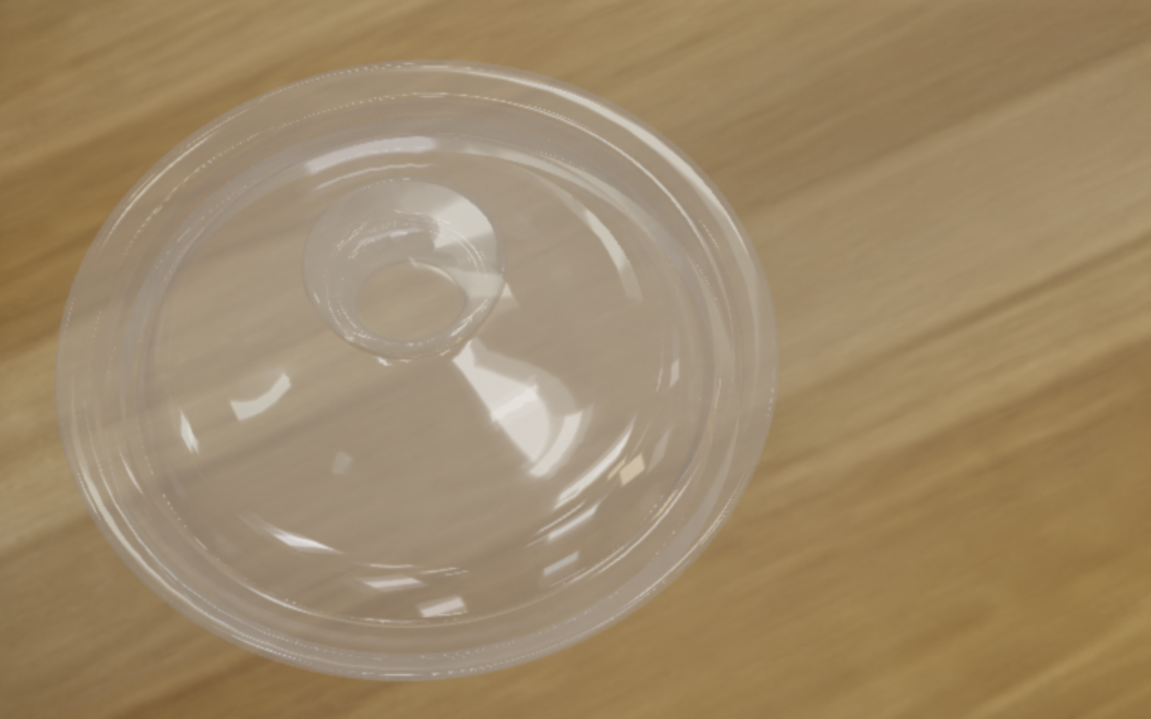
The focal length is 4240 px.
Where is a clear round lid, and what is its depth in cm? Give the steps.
Pixel: (295, 337)
Endpoints: (53, 370), (778, 370)
Apparent size = 778 - 53 = 725 px
Actual size ~ 9.3 cm
Depth = focal length * actual size / apparent size = 4240 * 9.3 / 725 = 54.4 cm
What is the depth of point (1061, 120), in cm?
57.7
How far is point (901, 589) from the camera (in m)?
0.540
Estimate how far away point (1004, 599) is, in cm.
53.9
